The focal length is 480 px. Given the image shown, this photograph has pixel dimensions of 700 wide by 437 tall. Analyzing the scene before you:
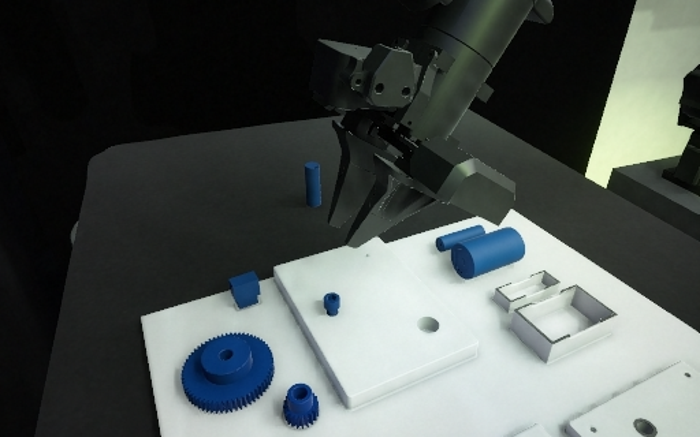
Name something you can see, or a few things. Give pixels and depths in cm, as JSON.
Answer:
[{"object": "thick blue cylinder", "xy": [481, 261], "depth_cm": 40.4}]

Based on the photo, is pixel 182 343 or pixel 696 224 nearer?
pixel 182 343

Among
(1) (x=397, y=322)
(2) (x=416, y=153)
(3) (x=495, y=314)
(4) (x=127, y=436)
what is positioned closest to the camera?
(2) (x=416, y=153)

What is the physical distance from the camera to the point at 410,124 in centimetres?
30.3

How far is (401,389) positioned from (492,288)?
0.447ft

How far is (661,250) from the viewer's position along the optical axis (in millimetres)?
467

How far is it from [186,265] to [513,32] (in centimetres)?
33.9

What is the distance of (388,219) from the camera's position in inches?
13.34

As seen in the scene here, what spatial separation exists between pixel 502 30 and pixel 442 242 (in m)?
0.204

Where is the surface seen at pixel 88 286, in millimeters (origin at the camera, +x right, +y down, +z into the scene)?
(-233, 60, 425)

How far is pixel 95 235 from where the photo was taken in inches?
19.37

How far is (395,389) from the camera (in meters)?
0.321

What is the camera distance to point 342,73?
27.2 cm

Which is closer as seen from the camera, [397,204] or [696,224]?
[397,204]

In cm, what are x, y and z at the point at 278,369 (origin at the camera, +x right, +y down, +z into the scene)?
(-5.1, 10.7, 33.8)

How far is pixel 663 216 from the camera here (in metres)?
0.567

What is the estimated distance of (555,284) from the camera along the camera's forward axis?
396mm

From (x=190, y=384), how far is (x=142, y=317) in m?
0.096
